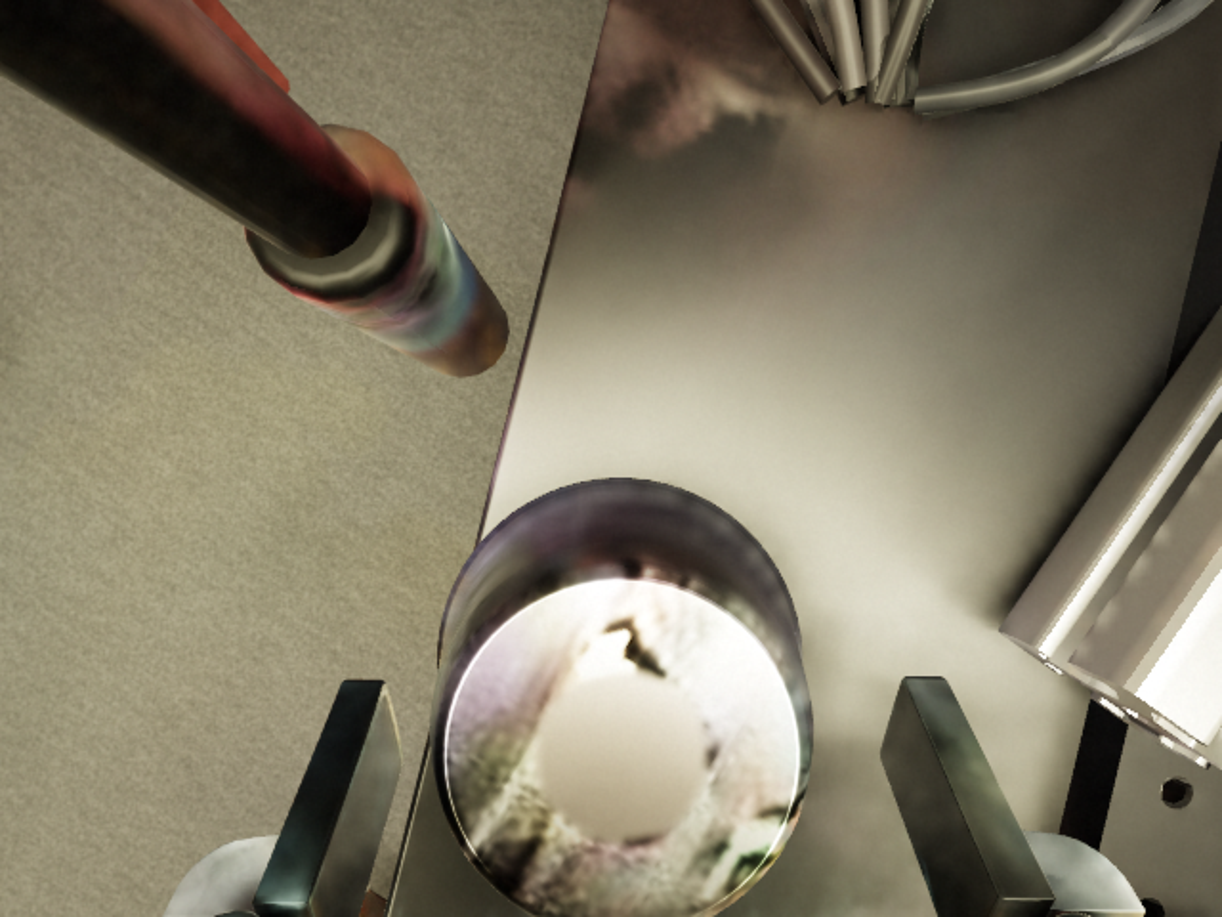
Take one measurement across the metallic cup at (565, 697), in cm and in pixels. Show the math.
True size ≈ 5.6 cm
Opposite edges: (433, 697), (809, 697)
Size in the image = 809 - 433 = 376 px
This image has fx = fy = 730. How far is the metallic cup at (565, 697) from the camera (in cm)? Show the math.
Distance = focal length · true size / size in the image = 730 · 5.6 / 376 = 10.9 cm
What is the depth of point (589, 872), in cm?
10.9
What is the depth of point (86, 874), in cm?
106.2
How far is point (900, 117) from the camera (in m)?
0.161
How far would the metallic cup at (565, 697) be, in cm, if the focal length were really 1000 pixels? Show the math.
Distance = focal length · true size / size in the image = 1000 · 5.6 / 376 = 14.9 cm
